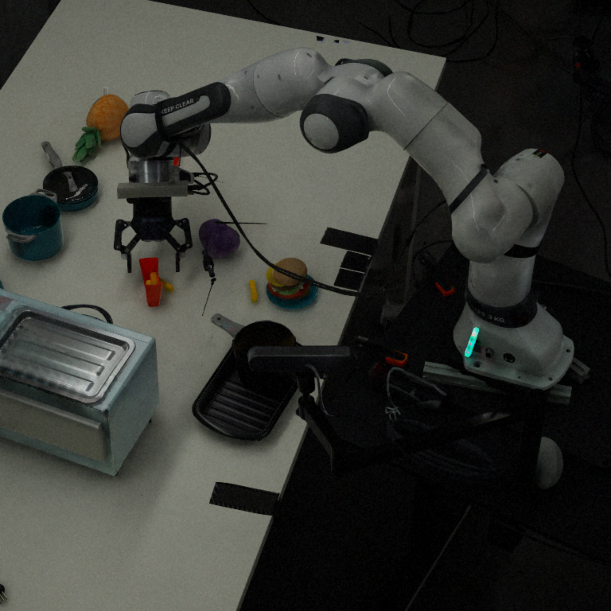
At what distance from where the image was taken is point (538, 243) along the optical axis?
8.779ft

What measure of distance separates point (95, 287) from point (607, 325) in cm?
99.1

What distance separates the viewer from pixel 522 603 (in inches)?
136.50

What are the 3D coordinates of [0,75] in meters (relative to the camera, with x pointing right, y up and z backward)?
(-0.774, 0.584, -3.939)

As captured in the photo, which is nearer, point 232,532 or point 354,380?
point 232,532

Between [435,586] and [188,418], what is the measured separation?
0.948 meters

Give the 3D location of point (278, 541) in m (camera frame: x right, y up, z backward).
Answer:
(-0.061, -0.542, -3.571)

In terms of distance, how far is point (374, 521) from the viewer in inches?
142.23

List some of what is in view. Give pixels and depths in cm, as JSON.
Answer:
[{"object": "light blue toaster oven", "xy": [25, 421], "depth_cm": 264.7}, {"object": "orange pineapple", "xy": [103, 126], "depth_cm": 327.5}, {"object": "metal tray", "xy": [73, 370], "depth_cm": 262.5}, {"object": "teal pot", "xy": [43, 227], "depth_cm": 314.0}]

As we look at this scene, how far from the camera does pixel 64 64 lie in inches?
138.03

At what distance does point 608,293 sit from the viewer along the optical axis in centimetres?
300.2

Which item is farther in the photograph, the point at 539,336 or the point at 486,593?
the point at 486,593

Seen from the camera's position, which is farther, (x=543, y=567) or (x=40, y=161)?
(x=543, y=567)

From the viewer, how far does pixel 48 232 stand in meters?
3.028

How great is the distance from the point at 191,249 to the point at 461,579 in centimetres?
101.6

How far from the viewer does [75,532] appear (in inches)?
103.93

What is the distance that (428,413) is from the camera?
282.7 cm

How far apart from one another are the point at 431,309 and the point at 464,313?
0.167m
